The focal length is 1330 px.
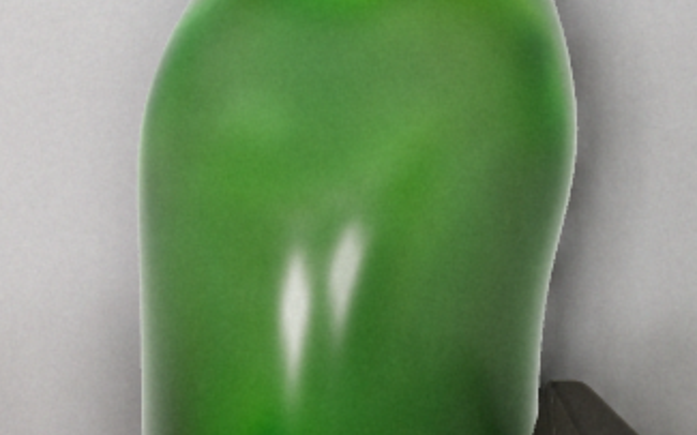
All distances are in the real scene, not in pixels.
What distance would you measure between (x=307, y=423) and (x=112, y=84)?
5.5 cm

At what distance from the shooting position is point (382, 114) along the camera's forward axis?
0.11 m

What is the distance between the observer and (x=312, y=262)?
0.346 feet

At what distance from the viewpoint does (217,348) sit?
108 millimetres

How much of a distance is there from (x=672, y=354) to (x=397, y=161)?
0.164 feet

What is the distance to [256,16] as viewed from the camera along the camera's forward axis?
111 mm

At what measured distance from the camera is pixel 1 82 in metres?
0.15

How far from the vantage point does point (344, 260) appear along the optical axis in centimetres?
10.5

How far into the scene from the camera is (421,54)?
10.8 cm

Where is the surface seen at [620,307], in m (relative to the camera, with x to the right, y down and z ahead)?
(0.028, 0.010, 0.141)

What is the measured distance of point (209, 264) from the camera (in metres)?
0.11

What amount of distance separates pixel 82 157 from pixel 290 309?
0.165 ft

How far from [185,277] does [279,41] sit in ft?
0.07

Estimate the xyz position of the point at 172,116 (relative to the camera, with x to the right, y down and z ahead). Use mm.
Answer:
(-15, -9, 112)

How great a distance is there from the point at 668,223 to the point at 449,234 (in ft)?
0.14

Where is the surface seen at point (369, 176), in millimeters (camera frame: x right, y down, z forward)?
(2, -3, 106)

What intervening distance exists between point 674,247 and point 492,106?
1.60 inches

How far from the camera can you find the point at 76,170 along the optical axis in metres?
0.15
